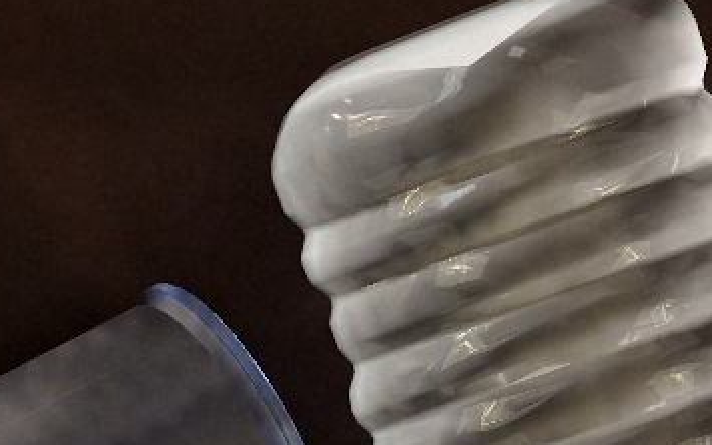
<question>In three-dimensional space, how far apart are the clear water bottle seen at (534, 393) and the surface at (249, 183)?</question>
<answer>The clear water bottle seen at (534, 393) and the surface at (249, 183) are 2.8 in apart.</answer>
<question>Could you estimate how far the clear water bottle seen at (534, 393) is from the camera?</question>
<answer>Relative to the camera, the clear water bottle seen at (534, 393) sits at a depth of 26.3 in.</answer>
<question>The surface at (29, 313): more than 20 in from the lens or not?</question>
<answer>Yes</answer>
<question>From this vantage point, how far off is the surface at (3, 419)?</question>
<answer>From the lens, the surface at (3, 419) is about 26.3 in away.</answer>
<question>Distance from the surface at (173, 347) to the surface at (3, 419)?</question>
<answer>The actual distance between the surface at (3, 419) and the surface at (173, 347) is close to 1.0 in.</answer>
